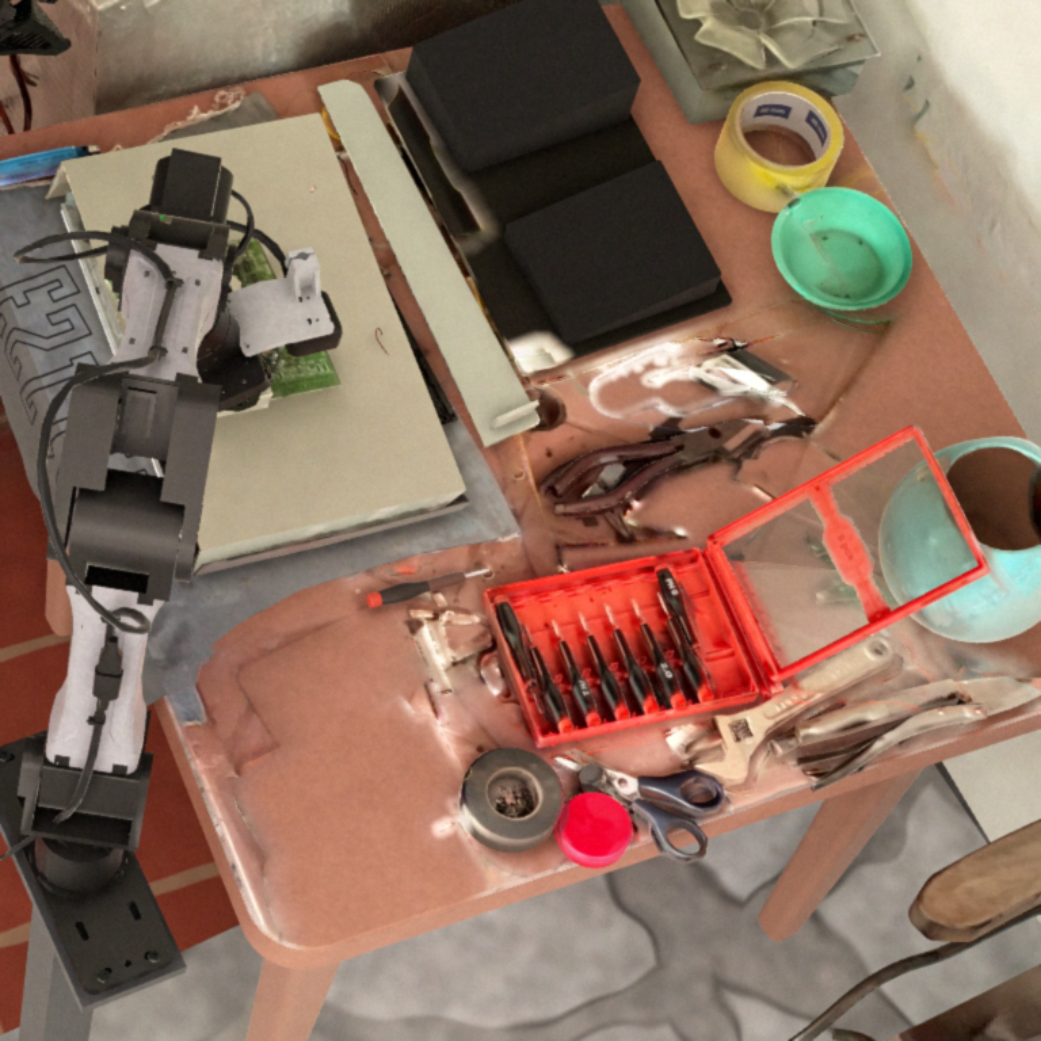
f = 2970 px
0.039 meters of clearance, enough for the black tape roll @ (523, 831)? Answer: No
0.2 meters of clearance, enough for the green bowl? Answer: Yes
